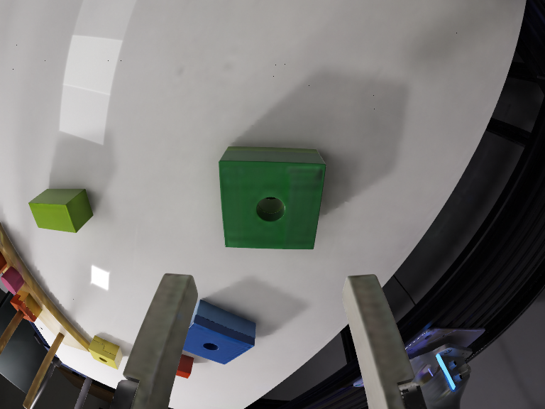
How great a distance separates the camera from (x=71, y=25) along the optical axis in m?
0.104

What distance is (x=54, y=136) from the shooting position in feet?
0.479

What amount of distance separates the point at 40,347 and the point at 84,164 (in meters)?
0.955

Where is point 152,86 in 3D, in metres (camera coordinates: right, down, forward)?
(-0.079, -0.078, 0.136)

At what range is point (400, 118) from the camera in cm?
14.7

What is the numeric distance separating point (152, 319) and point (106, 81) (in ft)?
0.515

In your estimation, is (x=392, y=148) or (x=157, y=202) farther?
(x=157, y=202)

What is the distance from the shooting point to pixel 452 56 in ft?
0.396

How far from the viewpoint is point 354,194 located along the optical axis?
0.575ft

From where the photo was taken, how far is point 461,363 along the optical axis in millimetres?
306

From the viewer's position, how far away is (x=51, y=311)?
25.1cm

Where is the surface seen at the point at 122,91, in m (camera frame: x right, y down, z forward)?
(-0.104, -0.078, 0.136)

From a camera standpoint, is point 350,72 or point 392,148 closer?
point 350,72

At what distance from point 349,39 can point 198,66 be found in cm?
9.6

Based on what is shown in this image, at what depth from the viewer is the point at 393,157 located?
6.32 inches

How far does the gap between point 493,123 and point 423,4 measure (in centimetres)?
79.8

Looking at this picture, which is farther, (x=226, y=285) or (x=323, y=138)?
(x=226, y=285)
